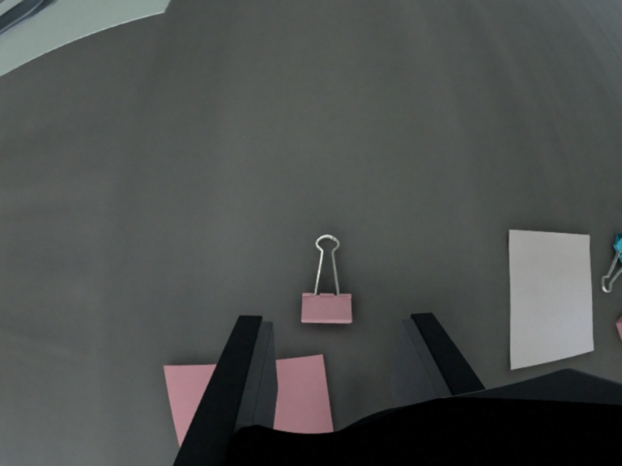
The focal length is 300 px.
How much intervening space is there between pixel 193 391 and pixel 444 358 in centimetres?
11.0

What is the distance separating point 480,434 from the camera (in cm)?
1.4

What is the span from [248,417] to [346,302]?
82 millimetres

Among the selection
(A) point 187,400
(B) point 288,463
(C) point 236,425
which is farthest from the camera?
(A) point 187,400

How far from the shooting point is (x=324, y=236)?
135mm

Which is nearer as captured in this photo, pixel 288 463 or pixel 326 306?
pixel 288 463

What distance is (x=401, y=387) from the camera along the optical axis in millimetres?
75

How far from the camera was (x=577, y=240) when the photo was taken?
134 millimetres

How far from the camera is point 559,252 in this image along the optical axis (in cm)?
13.4

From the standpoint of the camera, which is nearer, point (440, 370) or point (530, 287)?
point (440, 370)

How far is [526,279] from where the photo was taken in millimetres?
131

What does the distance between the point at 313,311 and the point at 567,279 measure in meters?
0.15

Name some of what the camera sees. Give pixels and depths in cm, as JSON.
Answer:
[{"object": "white sticky note", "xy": [547, 299], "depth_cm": 12.8}, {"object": "blue binder clip", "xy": [617, 248], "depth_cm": 13.0}, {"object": "pink binder clip", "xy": [317, 313], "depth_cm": 12.1}]

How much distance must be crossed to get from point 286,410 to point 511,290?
0.12 meters

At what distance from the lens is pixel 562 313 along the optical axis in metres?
0.13

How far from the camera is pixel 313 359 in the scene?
123 millimetres

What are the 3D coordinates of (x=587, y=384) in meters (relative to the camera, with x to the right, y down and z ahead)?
(0.015, 0.008, 0.010)

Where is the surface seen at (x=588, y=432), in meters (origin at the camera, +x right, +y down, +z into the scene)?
(0.019, 0.014, 0.012)
